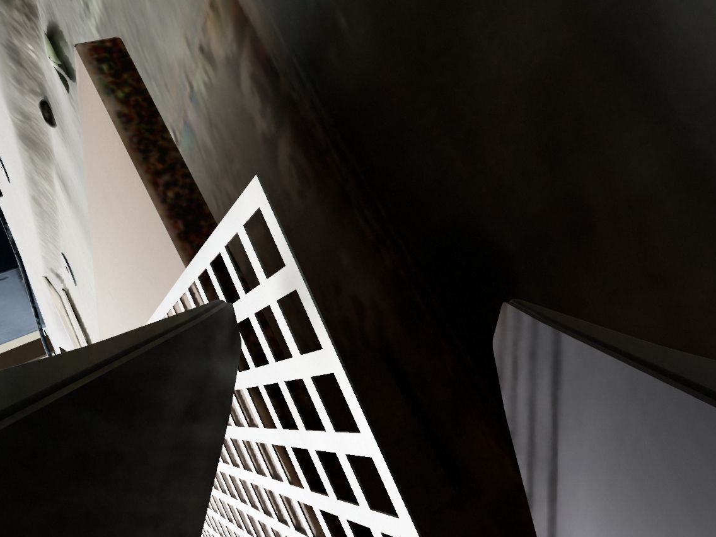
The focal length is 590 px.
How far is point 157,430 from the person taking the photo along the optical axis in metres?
0.06

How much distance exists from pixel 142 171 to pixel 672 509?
13.4 centimetres

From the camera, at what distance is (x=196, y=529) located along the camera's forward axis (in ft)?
0.26

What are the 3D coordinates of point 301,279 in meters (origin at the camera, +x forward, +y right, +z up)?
(0.085, -0.008, -0.002)

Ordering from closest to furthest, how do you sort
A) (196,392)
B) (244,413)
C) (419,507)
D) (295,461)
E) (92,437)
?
(92,437) < (196,392) < (295,461) < (244,413) < (419,507)

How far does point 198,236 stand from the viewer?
14.7cm

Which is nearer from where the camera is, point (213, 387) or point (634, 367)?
point (634, 367)

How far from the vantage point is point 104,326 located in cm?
35.9

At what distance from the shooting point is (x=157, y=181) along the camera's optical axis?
14.8cm

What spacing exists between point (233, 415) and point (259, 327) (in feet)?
0.20

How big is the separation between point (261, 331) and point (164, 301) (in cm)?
7.9

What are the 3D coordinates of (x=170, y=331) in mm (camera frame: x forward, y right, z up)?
(69, -22, -7)

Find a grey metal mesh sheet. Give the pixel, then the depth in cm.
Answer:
(330,438), 9.9 cm

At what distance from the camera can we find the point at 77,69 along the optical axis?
16.0cm

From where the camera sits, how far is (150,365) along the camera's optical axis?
61 mm

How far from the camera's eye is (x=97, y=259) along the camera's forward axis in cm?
27.3

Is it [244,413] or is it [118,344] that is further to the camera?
[244,413]
